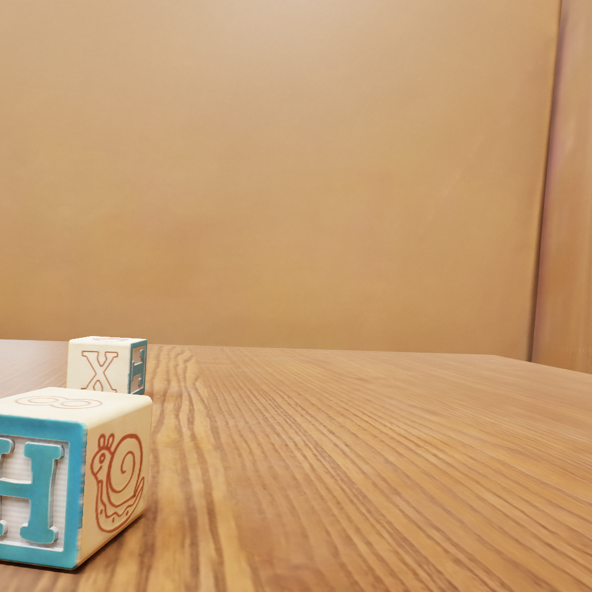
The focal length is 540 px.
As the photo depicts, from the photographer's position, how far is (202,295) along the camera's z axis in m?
0.583

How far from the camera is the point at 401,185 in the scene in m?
0.639

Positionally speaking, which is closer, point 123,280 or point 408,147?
point 123,280

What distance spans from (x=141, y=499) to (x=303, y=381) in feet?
0.784

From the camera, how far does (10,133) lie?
53.7 cm

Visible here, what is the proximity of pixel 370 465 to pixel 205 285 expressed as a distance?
0.422 meters

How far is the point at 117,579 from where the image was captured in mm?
106

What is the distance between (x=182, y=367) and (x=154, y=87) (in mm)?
321

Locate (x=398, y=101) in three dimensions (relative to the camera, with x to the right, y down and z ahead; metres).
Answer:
(0.121, -0.229, 0.634)

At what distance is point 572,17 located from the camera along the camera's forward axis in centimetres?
65.8

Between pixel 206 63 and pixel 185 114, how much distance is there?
0.060m

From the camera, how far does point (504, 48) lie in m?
0.666

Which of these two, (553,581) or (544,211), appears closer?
(553,581)

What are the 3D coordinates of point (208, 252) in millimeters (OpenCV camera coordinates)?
(-94, -46, 584)

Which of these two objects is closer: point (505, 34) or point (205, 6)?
point (205, 6)

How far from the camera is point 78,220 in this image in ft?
1.812

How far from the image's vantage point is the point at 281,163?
601 mm
